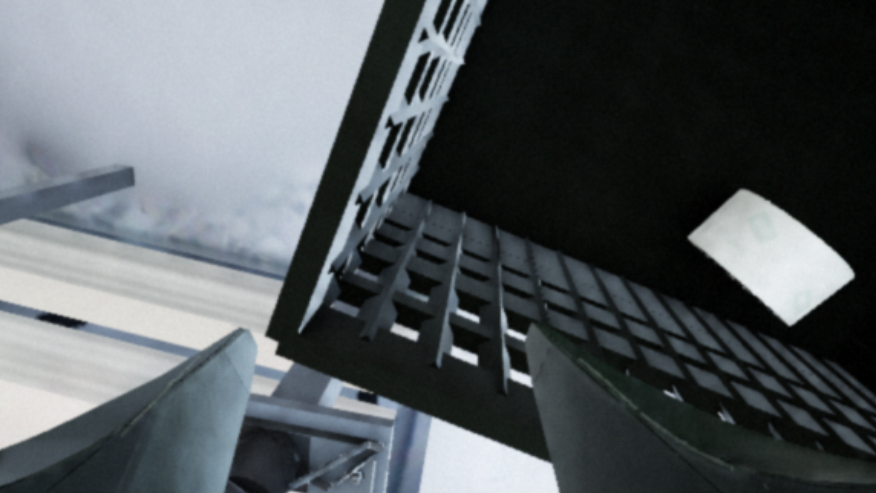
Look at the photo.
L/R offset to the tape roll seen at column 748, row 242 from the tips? It comes to 24.3 cm to the right.
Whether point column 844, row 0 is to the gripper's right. yes
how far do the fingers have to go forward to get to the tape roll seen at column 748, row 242 Something like 14.9 cm.
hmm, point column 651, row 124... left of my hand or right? Right, that's it.
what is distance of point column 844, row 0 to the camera That's 36.3 cm.
